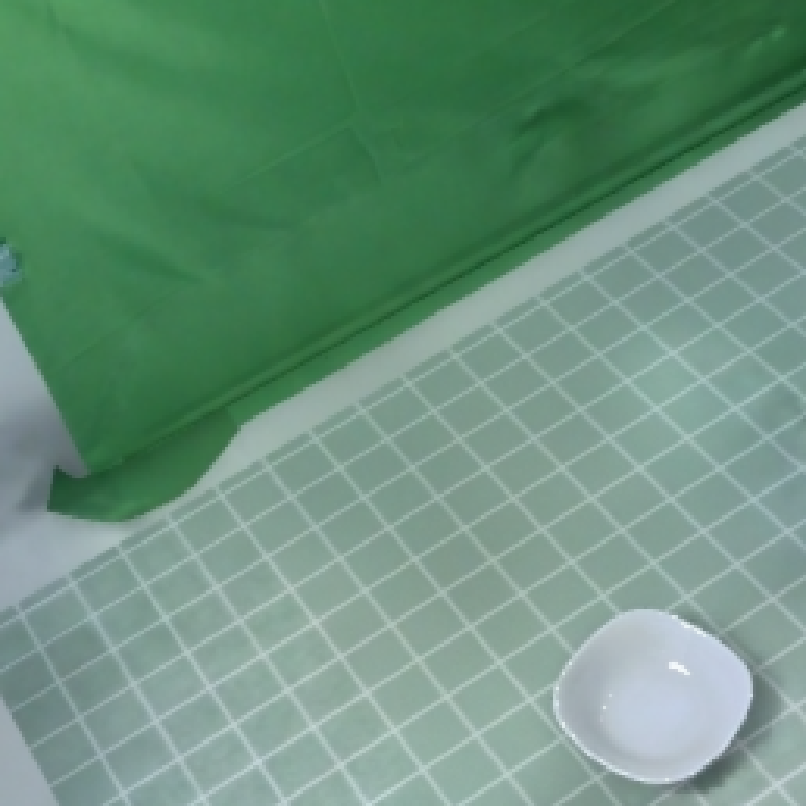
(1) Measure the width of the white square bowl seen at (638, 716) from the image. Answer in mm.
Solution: About 127mm.
